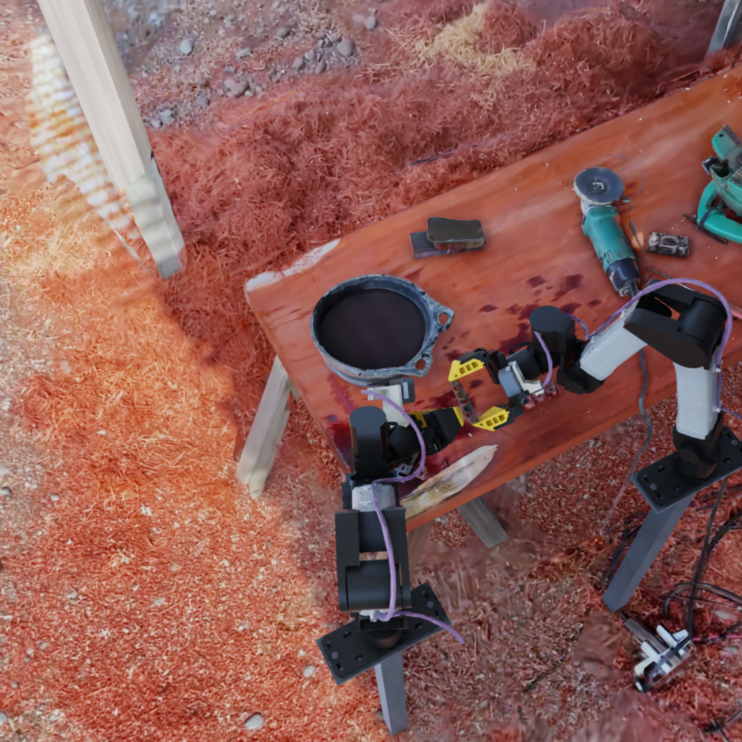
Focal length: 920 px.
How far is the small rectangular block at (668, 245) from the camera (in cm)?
184.0
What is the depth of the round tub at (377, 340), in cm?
184.0
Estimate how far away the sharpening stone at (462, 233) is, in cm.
187.2
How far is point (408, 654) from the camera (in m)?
2.264
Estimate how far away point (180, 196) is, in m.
2.964
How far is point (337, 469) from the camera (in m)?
2.526
